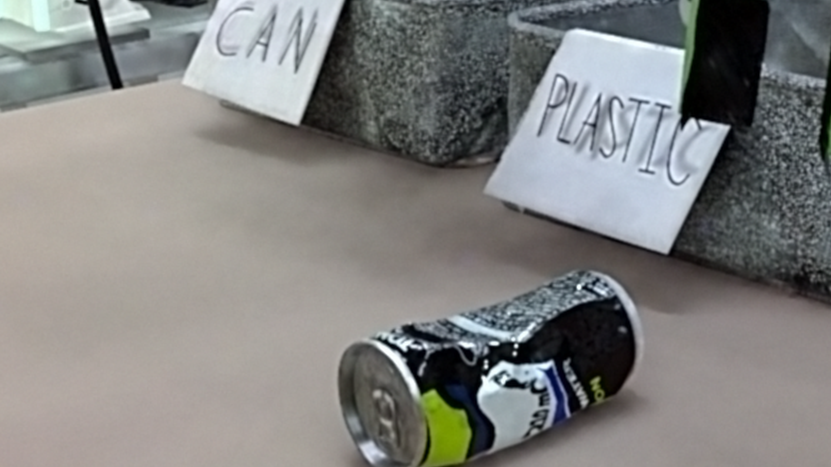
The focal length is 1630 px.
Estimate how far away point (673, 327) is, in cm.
72.1
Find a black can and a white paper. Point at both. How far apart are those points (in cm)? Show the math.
Black can: at (461, 413), depth ≈ 58.3 cm
White paper: at (606, 182), depth ≈ 76.5 cm
Gap across the image ≈ 10.5 cm
Depth gap = 76.5 - 58.3 = 18.2 cm
Straight-line distance = √(gap across the image² + depth gap²) = √(10.5² + 18.2²) = 21.0 cm
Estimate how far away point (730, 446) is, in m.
0.61
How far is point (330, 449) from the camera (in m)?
0.62
